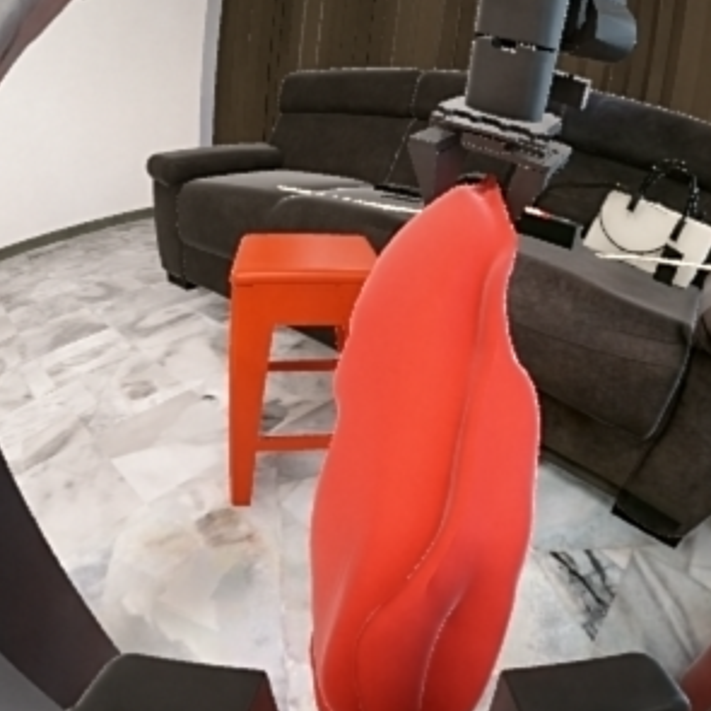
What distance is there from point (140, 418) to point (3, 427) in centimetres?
42.6

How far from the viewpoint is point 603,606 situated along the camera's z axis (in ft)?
2.24

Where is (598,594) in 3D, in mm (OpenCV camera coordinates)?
(460, 435, 708)

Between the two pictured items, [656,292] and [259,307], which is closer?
[259,307]

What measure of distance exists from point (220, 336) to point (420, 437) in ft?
4.75

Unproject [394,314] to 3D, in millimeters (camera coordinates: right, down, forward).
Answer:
(17, -19, 209)

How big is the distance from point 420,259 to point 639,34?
1.78 metres

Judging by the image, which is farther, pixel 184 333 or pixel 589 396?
pixel 184 333

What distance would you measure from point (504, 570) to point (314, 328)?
1.29m

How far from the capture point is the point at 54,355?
1365 millimetres

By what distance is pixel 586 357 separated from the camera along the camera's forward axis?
0.81m

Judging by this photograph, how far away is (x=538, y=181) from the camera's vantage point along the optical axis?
0.27 m

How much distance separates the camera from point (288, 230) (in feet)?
4.19

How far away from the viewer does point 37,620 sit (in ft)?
0.87

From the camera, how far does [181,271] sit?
181.7cm

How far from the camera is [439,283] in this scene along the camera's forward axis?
0.676ft

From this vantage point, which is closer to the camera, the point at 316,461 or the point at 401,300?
the point at 401,300

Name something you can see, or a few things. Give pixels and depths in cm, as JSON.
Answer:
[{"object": "white handbag", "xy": [678, 234], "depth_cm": 90.5}, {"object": "red stool", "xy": [309, 275], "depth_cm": 70.5}]
